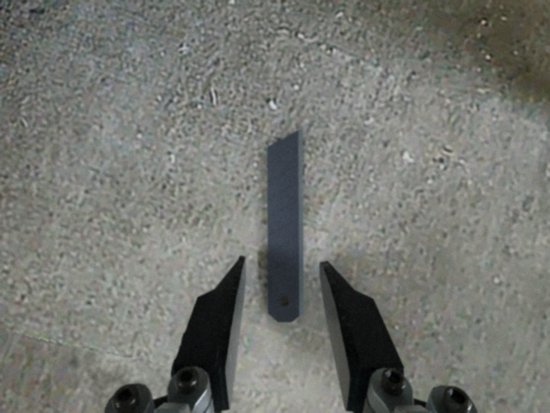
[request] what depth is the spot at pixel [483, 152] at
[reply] 150 mm
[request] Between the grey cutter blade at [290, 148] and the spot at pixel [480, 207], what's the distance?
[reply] 102 mm
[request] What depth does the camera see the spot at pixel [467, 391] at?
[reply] 147 mm
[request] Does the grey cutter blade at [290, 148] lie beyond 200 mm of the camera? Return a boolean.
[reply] false
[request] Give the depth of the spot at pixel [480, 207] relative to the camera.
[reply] 149 mm
